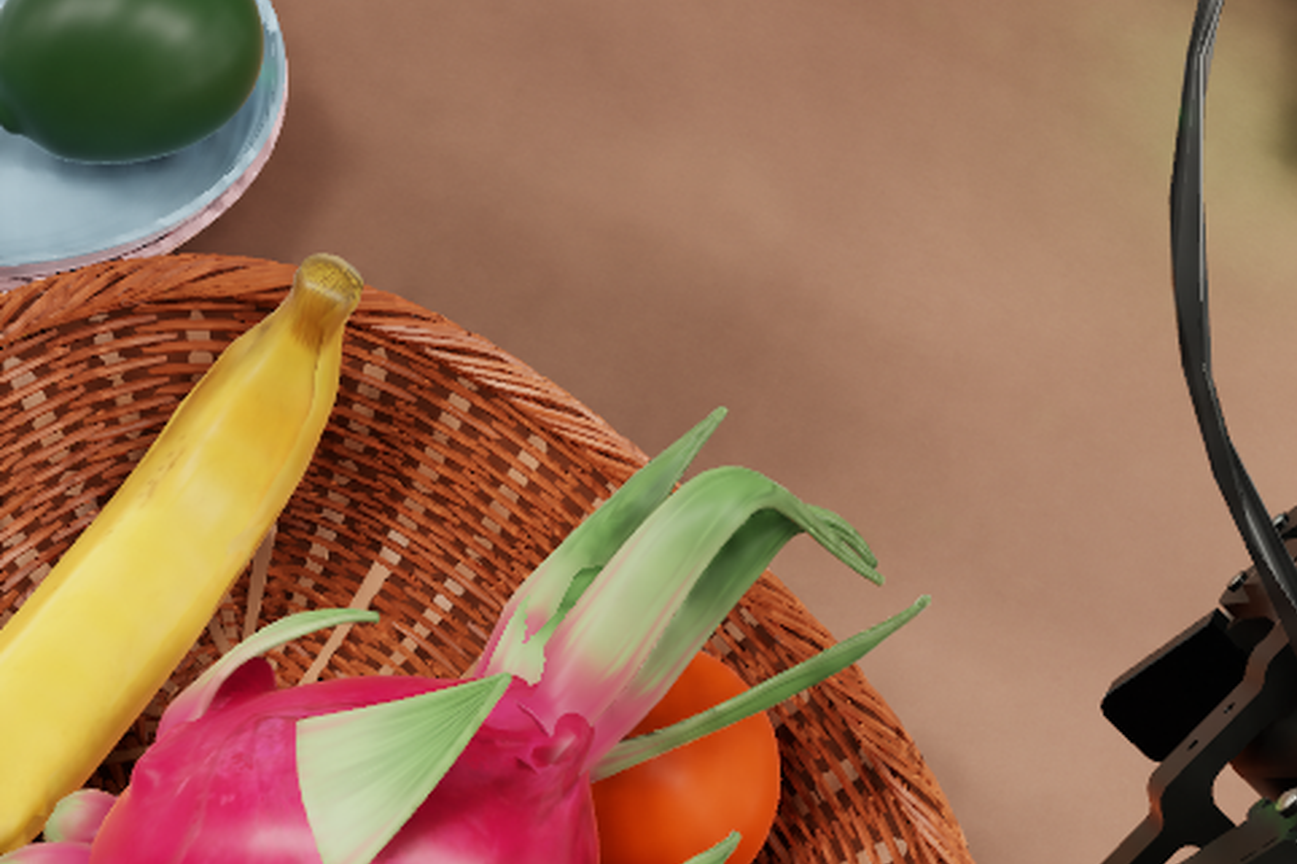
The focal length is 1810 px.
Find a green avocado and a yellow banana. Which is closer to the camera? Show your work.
Green avocado: at (160, 82), depth ≈ 54.4 cm
Yellow banana: at (154, 604), depth ≈ 47.7 cm
Depths: 47.7 < 54.4
Closer: yellow banana
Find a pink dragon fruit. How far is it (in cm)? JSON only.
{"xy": [402, 811], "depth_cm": 39.0}
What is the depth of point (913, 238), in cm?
69.6
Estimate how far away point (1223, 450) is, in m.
0.280
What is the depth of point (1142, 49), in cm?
79.2
